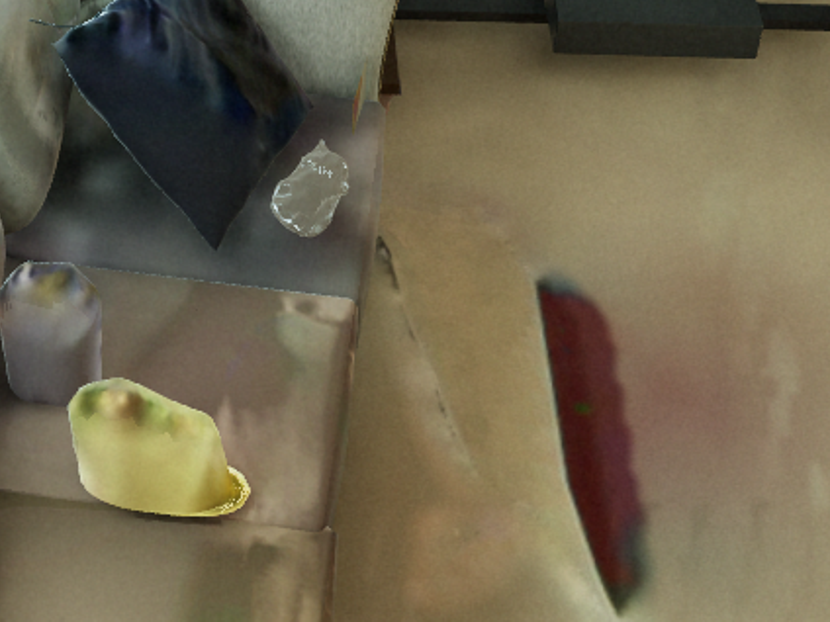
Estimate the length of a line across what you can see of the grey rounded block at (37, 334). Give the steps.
Actual size ≈ 16.0 cm
Endpoints: (0, 334), (101, 334)
Size in pixels = 101 - 0 = 101 px
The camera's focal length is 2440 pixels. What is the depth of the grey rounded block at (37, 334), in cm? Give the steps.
Distance from the camera = focal length * actual size / size in pixels = 2440 * 16.0 / 101 = 386.5 cm
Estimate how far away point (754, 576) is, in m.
4.348
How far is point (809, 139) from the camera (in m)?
5.218
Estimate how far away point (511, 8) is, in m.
5.305
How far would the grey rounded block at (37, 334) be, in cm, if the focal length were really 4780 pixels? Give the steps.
Distance from the camera = focal length * actual size / size in pixels = 4780 * 16.0 / 101 = 757.2 cm
